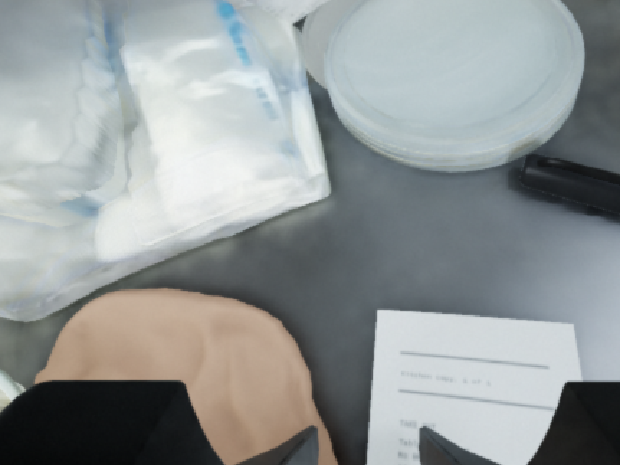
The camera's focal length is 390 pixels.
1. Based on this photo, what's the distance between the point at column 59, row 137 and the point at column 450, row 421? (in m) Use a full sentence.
The actual distance between the point at column 59, row 137 and the point at column 450, row 421 is close to 0.217 metres.
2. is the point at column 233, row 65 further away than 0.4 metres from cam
No
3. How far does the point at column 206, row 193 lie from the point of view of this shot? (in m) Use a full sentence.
The camera sees the point at column 206, row 193 at a depth of 0.203 metres.
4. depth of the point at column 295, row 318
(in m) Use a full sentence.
From the look of it, the point at column 295, row 318 is 0.194 metres from the camera.
